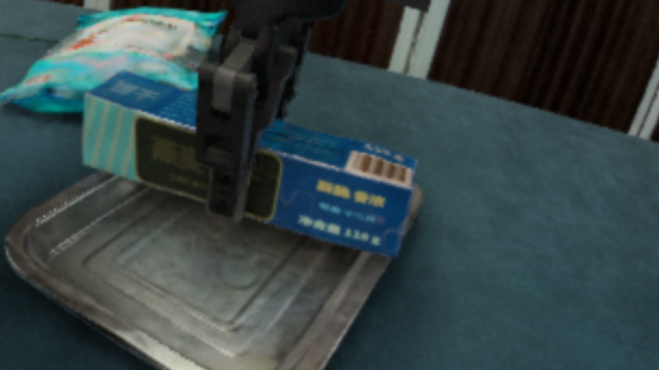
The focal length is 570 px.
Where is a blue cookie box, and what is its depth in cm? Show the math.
Pixel: (369, 209)
Edges: (318, 238), (344, 137)
Size in pixels = √((344 - 318)² + (238 - 137)²) = 104 px
Actual size ≈ 6.2 cm
Depth = focal length · actual size / size in pixels = 570 · 6.2 / 104 = 34.0 cm
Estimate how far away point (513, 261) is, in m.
0.385
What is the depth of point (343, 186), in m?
0.311
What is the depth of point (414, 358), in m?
0.287
